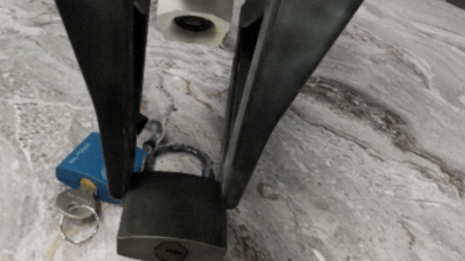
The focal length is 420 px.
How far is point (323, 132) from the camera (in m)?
0.292
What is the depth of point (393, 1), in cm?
51.9
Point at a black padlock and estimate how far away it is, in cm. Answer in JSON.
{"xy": [169, 234], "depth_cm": 12.0}
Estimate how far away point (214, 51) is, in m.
0.355
